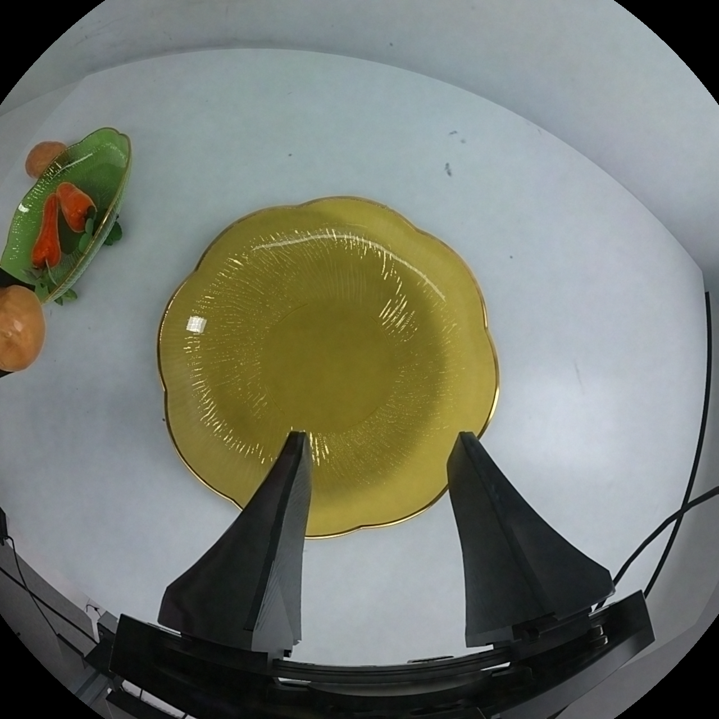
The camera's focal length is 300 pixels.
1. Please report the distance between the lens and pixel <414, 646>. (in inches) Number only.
8.3
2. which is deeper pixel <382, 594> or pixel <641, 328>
pixel <641, 328>
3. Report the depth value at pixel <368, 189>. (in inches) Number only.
9.9
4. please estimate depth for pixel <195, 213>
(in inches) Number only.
9.4
